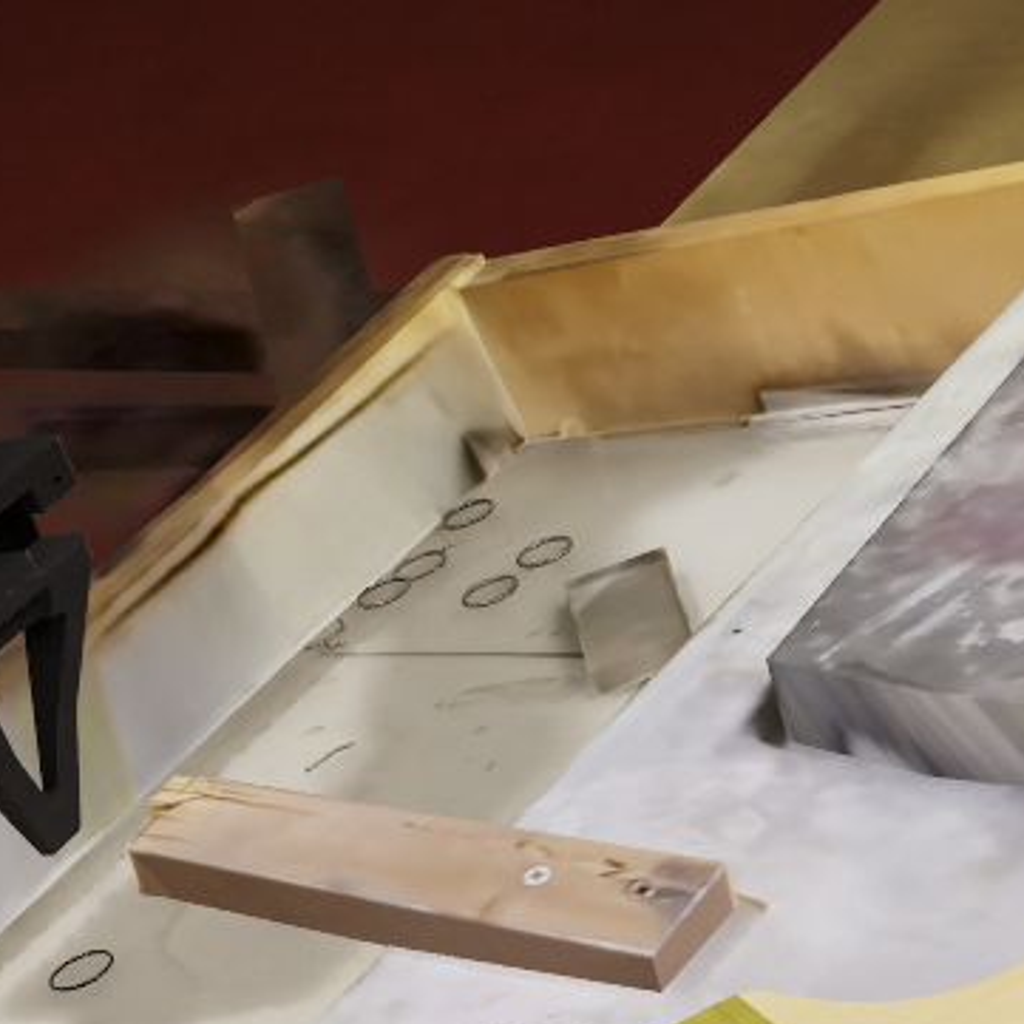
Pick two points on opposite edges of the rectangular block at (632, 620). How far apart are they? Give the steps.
True size ~ 3.1 cm
Endpoints: (578, 639), (683, 604)
Size in the image = sqrt((683 - 578)**2 + (639 - 604)**2) = 111 px
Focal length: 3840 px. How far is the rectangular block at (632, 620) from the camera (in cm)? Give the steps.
Distance = focal length * true size / size in the image = 3840 * 3.1 / 111 = 107.2 cm
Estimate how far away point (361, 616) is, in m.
1.188
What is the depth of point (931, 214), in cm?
111.5
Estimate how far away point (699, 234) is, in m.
1.178
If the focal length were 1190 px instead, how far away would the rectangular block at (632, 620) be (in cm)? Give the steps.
Distance = focal length * true size / size in the image = 1190 * 3.1 / 111 = 33.2 cm
